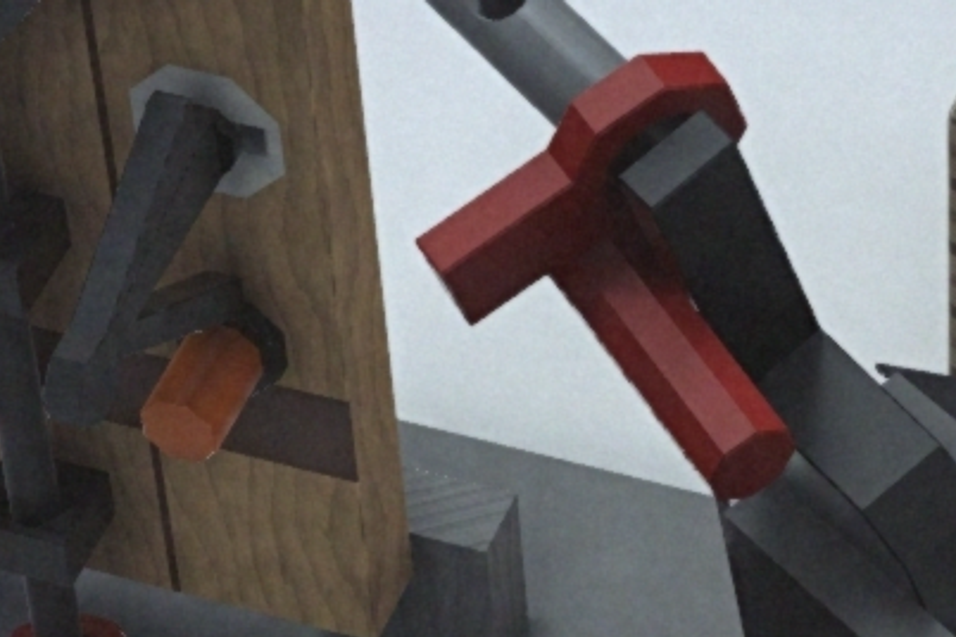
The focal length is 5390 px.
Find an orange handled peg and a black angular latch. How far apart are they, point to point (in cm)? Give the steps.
Orange handled peg: pixel (198, 419), depth ≈ 80.3 cm
Black angular latch: pixel (151, 203), depth ≈ 76.9 cm
Difference across the image ≈ 3.1 cm
Depth difference = 80.3 - 76.9 = 3.4 cm
Straight-line distance = sqrt(difference across the image^2 + depth difference^2) = sqrt(3.1^2 + 3.4^2) = 4.6 cm
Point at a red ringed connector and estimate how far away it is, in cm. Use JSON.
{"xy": [638, 305], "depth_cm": 48.6}
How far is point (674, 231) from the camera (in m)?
0.48
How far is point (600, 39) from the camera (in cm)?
49.1
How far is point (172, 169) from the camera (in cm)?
77.4
